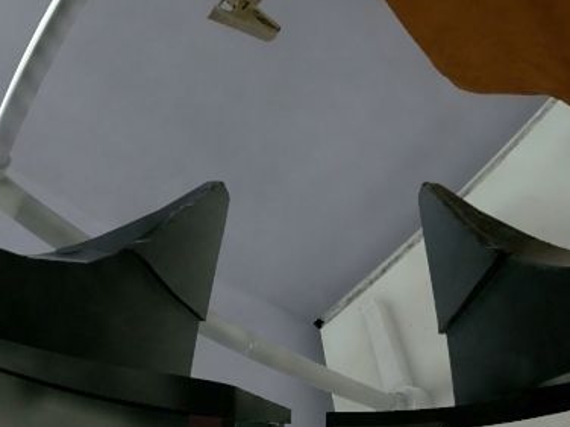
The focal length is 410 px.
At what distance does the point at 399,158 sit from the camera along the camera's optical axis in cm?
56.6

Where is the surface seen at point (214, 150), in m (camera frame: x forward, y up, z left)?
(0.547, 0.084, 0.096)

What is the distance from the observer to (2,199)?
241mm

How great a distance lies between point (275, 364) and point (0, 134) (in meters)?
0.28

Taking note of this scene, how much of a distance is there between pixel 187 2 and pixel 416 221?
463 mm

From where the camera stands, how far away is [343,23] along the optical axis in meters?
0.46

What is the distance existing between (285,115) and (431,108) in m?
0.20

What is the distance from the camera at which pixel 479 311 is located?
3.65 inches

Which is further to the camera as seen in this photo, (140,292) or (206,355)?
(206,355)

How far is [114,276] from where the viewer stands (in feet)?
0.27

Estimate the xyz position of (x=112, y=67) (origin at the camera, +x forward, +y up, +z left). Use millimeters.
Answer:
(473, 182, 223)

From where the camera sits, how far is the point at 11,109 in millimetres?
210

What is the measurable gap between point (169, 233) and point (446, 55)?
0.32 meters

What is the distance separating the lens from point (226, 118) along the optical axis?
522 mm

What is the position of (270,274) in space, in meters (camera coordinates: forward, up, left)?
(0.679, -0.102, 0.024)

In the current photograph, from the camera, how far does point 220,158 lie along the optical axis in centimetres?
55.4

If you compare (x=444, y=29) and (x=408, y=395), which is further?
(x=408, y=395)

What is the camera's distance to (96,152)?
0.54 meters

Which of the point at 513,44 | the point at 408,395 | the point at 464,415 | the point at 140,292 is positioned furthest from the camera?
the point at 408,395

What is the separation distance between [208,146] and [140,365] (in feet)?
1.55

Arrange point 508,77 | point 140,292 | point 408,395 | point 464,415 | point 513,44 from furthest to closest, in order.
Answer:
point 408,395
point 508,77
point 513,44
point 140,292
point 464,415

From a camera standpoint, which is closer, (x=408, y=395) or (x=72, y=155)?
(x=408, y=395)

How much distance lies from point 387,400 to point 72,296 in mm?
430
